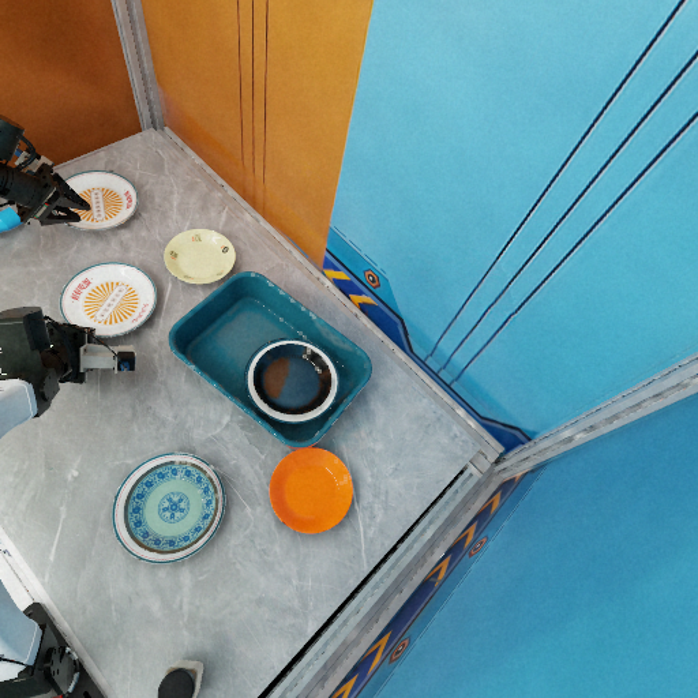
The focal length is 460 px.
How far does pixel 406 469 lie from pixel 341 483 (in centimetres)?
13.3

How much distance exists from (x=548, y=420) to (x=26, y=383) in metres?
0.801

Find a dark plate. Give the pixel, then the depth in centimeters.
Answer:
(282, 367), 89.8 centimeters

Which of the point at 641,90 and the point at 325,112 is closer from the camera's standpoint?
the point at 641,90

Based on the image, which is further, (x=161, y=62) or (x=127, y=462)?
(x=161, y=62)

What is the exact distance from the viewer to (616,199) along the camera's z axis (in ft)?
1.692

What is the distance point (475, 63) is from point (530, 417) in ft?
1.897

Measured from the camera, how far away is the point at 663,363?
0.591 metres

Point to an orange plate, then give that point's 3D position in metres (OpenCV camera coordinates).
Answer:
[306, 480], at (-0.078, 0.238, 0.841)

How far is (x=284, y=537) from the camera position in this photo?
0.796 meters

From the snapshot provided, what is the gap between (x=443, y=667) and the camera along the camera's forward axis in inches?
20.02

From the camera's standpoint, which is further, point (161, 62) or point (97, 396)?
point (161, 62)

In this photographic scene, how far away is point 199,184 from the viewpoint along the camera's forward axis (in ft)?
3.691

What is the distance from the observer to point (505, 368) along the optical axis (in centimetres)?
81.6

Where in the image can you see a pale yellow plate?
(186,250)

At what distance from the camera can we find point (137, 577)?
2.404 ft

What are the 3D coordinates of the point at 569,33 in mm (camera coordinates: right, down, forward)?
(216, -310, 457)

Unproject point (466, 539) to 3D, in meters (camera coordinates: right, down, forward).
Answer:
(0.211, 0.340, 0.830)

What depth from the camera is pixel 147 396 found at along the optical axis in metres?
0.867

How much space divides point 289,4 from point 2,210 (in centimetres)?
75.5

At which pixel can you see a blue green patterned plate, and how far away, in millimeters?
(175,516), 769 millimeters
